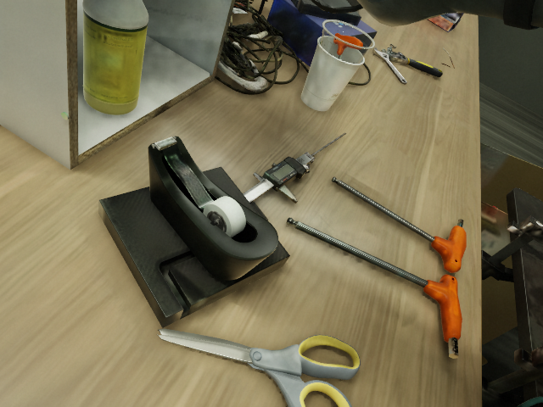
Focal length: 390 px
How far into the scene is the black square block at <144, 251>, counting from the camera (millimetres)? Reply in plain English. Roughly 379 mm.
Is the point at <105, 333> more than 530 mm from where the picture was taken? nope
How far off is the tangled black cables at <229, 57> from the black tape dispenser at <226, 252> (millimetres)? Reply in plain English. I'd say 477 mm.
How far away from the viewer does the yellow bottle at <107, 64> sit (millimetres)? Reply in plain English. Estimated at 445 mm.
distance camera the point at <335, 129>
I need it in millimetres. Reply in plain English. Somewhere near 699 mm.
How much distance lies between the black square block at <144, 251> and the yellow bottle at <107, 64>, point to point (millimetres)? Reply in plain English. It's about 227 mm.
